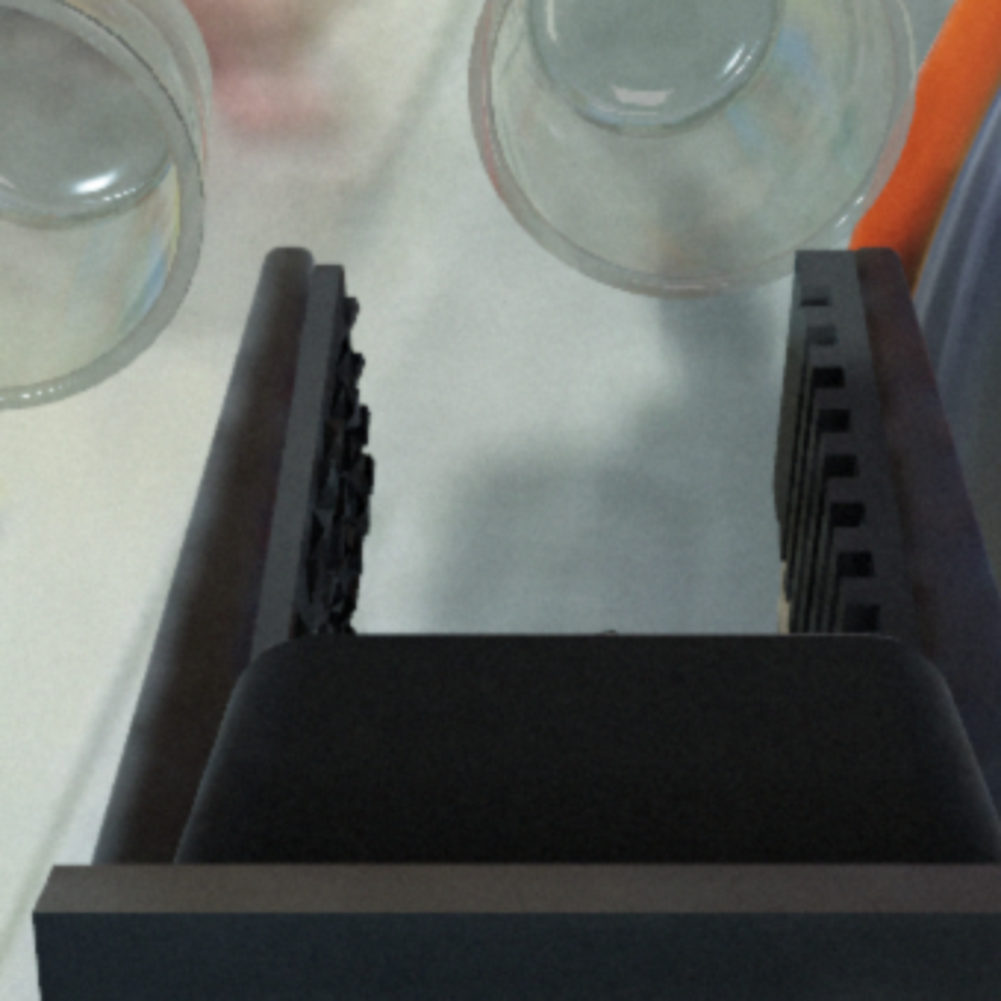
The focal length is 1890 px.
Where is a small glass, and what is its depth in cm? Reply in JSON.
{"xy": [649, 83], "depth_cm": 25.0}
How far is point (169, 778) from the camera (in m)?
0.100
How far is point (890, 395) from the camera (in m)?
0.122
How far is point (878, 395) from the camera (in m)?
0.123
